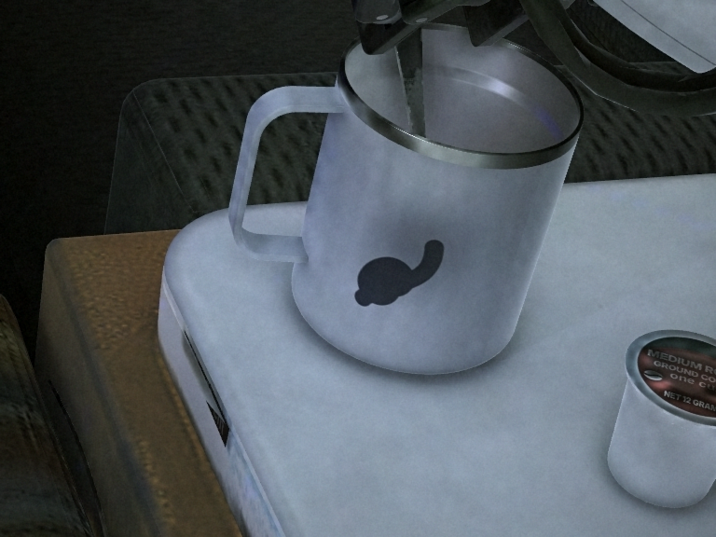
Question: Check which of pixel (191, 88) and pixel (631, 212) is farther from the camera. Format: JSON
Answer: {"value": "pixel (191, 88)"}

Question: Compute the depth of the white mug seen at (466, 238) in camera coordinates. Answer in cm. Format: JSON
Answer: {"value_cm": 57.1}

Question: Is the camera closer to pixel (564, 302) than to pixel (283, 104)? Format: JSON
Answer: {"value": false}

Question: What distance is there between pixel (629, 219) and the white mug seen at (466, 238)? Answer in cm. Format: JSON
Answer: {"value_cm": 17.2}

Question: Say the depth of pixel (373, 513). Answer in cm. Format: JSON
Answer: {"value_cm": 54.9}

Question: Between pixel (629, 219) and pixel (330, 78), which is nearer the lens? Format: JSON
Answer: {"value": "pixel (629, 219)"}

